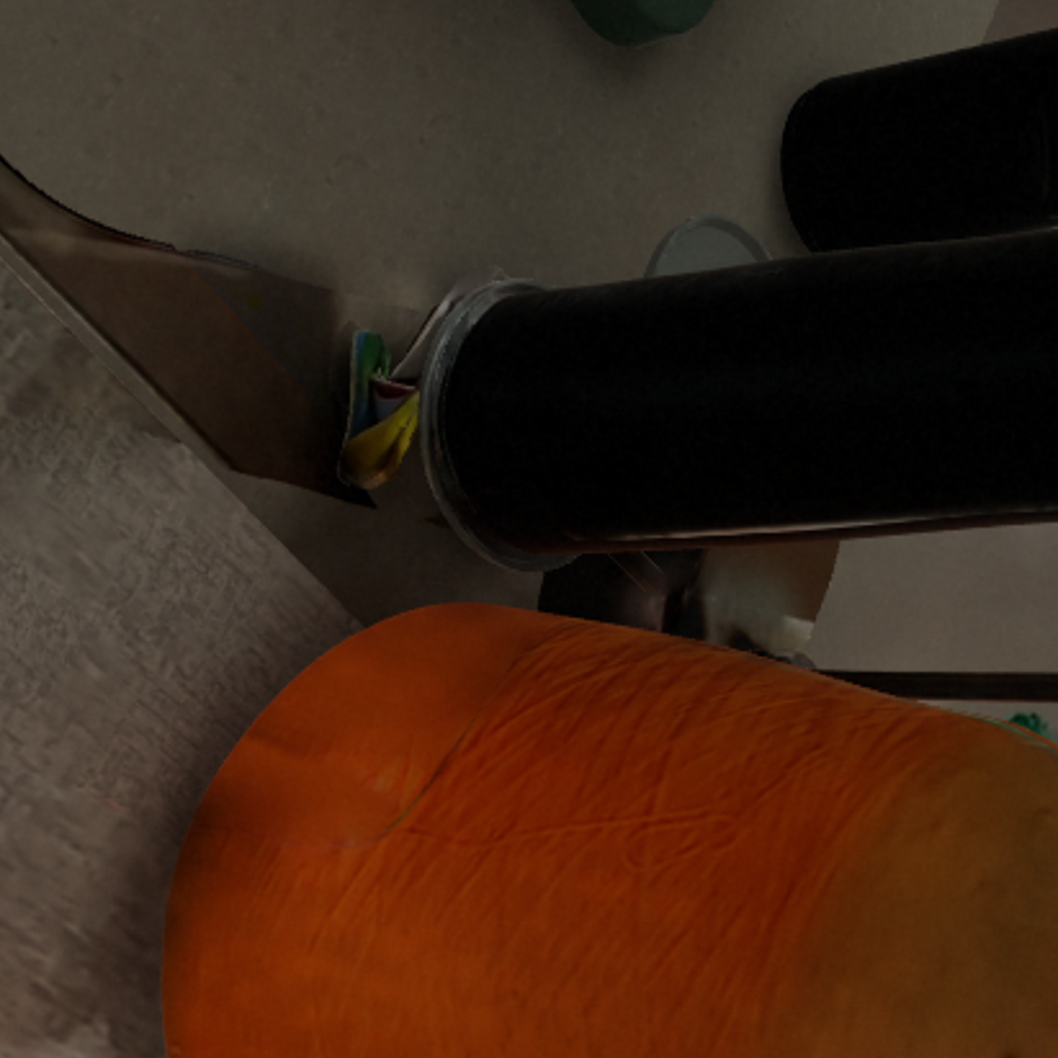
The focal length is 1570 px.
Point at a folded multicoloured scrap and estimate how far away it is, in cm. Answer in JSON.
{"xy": [389, 441], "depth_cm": 40.8}
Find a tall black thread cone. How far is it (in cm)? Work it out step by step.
Location: (732, 438)
Edges: (780, 257), (802, 543)
Apparent size = √((802 − 780)² + (543 − 257)²) = 287 px
Actual size ≈ 6.5 cm
Distance from the camera = focal length × actual size ÷ apparent size = 1570 × 6.5 ÷ 287 = 35.6 cm
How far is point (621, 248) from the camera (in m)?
0.53
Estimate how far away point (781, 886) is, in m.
0.26
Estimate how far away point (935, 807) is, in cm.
26.9
